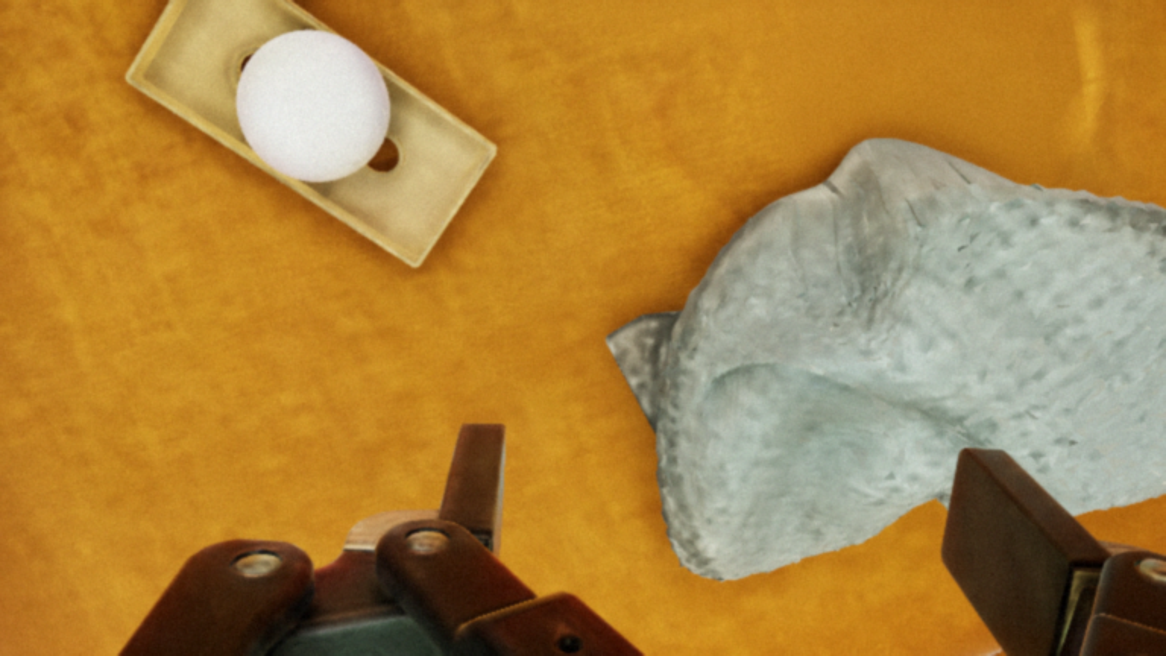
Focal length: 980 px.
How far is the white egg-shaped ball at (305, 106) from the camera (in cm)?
22.3
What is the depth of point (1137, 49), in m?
0.276
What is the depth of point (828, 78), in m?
0.270
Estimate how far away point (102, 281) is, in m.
0.272
